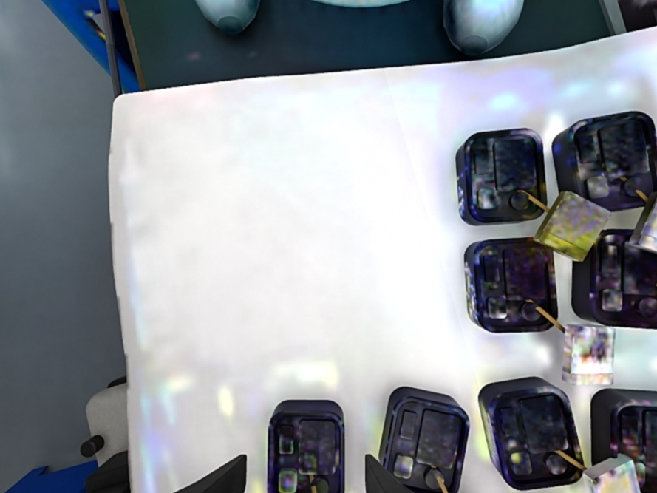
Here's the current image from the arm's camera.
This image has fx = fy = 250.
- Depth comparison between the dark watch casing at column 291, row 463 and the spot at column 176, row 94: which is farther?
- The spot at column 176, row 94.
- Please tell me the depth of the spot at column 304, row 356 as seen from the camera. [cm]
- 14.2 centimeters.
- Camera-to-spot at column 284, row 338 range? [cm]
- 14.4 centimeters.
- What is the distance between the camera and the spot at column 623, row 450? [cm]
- 12.0 centimeters.
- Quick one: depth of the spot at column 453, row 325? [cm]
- 14.1 centimeters.
